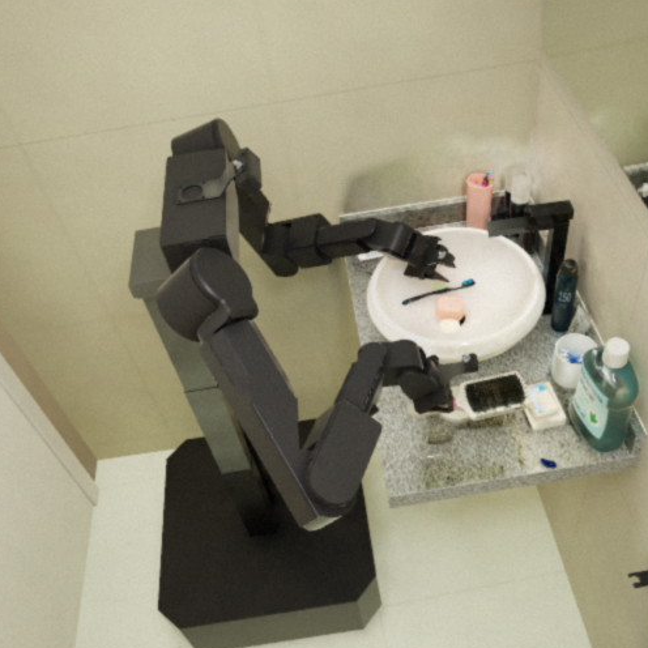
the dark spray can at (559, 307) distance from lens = 1.56 m
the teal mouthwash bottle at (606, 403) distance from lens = 1.29 m
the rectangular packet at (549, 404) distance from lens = 1.44 m
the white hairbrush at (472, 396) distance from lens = 1.38 m
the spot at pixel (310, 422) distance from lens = 2.31 m
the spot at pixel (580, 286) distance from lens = 1.57 m
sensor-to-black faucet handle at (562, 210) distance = 1.43 m
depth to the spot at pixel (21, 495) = 2.00 m
